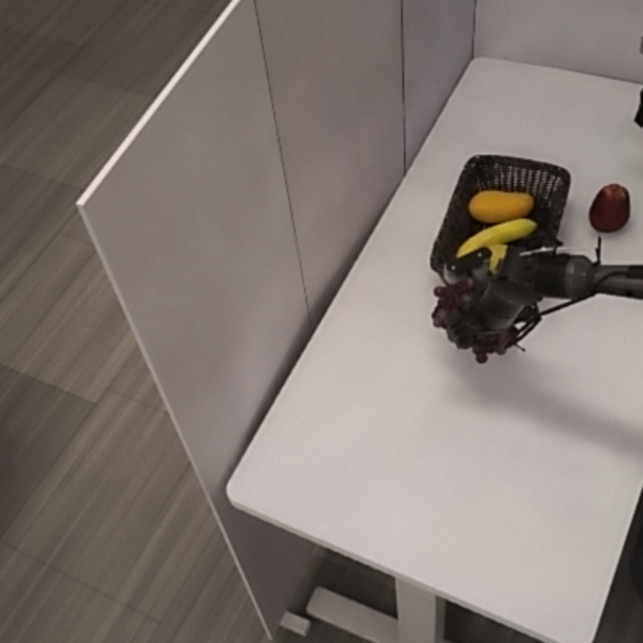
farther from lens, the dark red apple at 608,219 or point 162,452 ... Point 162,452
real distance the orange yellow mango at 504,209 to point 532,197 ... 0.12 m
the orange yellow mango at 504,209 distance from lens ... 1.65 m
point 639,487 vs point 578,258 farther ... Point 639,487
